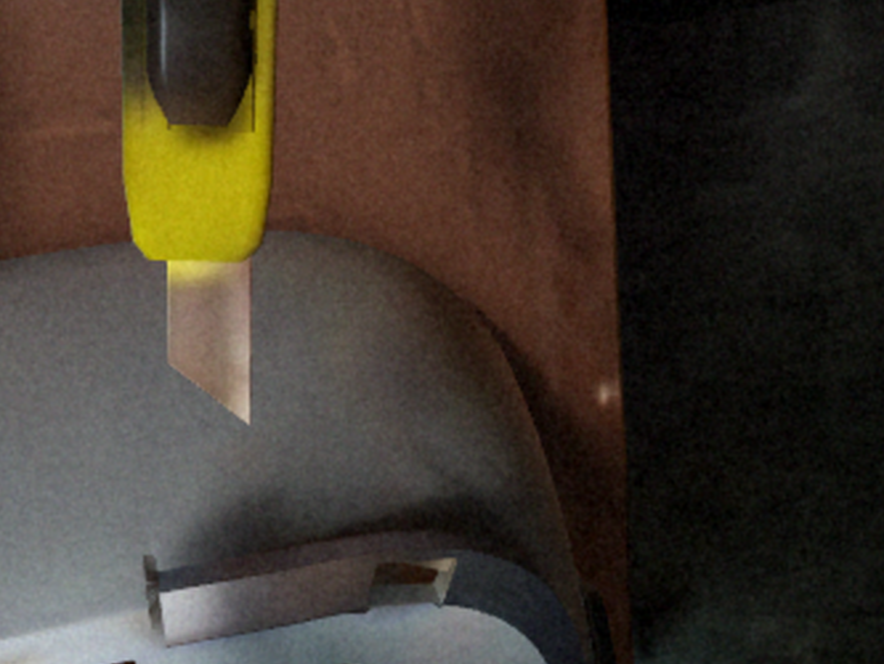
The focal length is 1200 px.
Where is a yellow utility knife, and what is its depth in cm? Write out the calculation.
Position in the image: (184, 9)
Edges: (122, 171), (273, 171)
Span in the image = 273 - 122 = 151 px
Actual span ~ 1.5 cm
Distance from the camera = focal length * actual span / span in the image = 1200 * 1.5 / 151 = 11.9 cm
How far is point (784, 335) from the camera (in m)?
1.062
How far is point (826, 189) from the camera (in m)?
0.991
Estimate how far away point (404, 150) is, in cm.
28.5
